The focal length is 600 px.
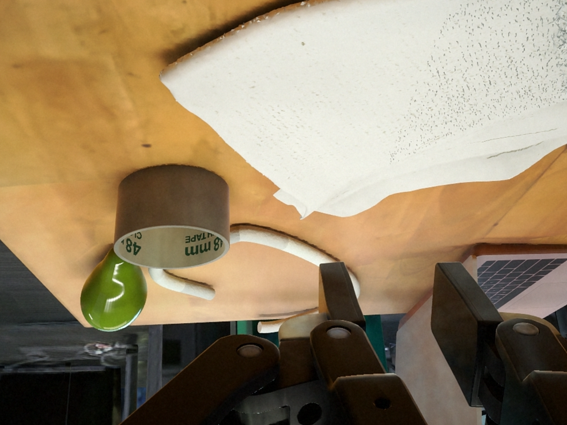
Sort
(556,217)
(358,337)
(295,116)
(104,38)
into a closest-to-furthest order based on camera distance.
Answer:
(358,337)
(104,38)
(295,116)
(556,217)

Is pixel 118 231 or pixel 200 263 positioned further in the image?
pixel 200 263

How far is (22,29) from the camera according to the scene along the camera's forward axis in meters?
0.304

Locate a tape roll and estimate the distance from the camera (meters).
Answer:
(178, 211), 0.419 meters

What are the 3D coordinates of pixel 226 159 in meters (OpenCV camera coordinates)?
(-0.041, -0.038, 0.432)

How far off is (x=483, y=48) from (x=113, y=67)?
20.1 cm

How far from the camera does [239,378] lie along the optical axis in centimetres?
10.9

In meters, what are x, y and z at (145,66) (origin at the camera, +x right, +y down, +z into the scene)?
(-0.077, -0.081, 0.336)

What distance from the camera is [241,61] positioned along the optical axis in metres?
0.314

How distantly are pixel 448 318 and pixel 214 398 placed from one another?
7.5 centimetres

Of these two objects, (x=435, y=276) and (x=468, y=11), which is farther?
(x=468, y=11)

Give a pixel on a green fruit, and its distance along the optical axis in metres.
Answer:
(127, 288), 0.566 metres

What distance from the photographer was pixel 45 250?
564mm

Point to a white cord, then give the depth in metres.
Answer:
(275, 241), 0.545 metres

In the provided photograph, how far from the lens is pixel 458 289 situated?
0.487 ft

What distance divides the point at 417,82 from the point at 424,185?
0.459ft

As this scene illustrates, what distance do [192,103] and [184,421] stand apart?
0.847 ft

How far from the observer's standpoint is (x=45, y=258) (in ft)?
1.914

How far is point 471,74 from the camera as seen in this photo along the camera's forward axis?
0.342 m

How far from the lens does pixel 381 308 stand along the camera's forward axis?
0.813 m
